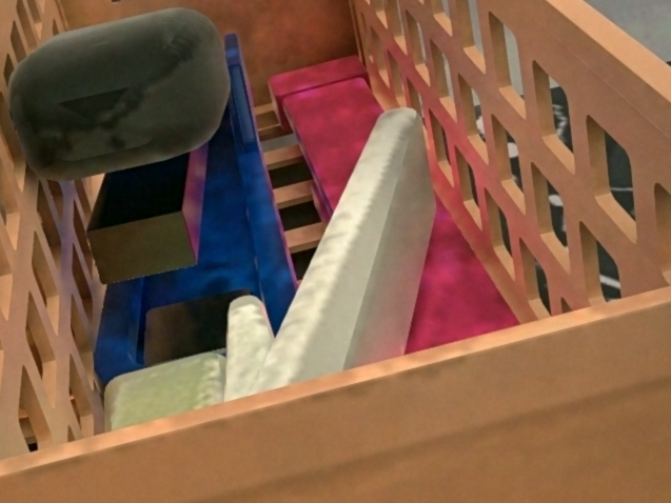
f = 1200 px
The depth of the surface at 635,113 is 13.5 centimeters.
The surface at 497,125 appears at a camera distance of 20.6 centimeters.
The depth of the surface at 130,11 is 32.8 centimeters.
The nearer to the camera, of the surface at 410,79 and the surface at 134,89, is the surface at 134,89.
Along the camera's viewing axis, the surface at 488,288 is 22.3 centimeters out.
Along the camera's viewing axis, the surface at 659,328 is 9.0 centimeters out.
